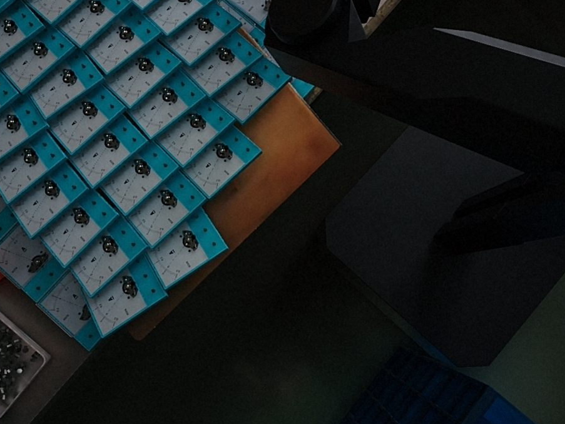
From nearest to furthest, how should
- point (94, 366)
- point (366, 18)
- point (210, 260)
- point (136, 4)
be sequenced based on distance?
point (366, 18)
point (210, 260)
point (136, 4)
point (94, 366)

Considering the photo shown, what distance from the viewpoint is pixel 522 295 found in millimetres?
1273

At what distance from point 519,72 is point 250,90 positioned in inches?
17.54

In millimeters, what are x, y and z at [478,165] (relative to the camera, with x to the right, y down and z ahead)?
(567, -135, 1331)

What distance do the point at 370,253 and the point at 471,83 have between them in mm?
909

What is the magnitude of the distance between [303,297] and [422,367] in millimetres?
426

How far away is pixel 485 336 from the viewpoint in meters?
1.252

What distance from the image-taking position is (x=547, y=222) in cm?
81.5

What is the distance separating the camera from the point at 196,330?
1466 millimetres

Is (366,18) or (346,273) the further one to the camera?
(346,273)

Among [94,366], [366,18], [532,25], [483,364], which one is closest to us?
[366,18]

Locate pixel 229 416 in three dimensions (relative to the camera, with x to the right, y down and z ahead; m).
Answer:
(-0.168, 0.645, 1.426)

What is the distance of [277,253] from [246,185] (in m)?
0.786

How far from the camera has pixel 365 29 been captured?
842 mm

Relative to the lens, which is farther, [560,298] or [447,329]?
[560,298]

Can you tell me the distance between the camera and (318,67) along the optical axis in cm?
48.8

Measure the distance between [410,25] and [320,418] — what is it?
1380 millimetres

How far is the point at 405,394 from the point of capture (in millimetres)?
1166

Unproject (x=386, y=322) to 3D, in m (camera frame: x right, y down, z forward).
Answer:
(0.341, 0.363, 1.484)

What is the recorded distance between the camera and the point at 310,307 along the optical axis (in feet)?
4.875

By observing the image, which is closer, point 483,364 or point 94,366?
point 483,364

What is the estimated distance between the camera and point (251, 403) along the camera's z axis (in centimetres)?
143.4

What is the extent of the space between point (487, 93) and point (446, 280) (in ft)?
3.174
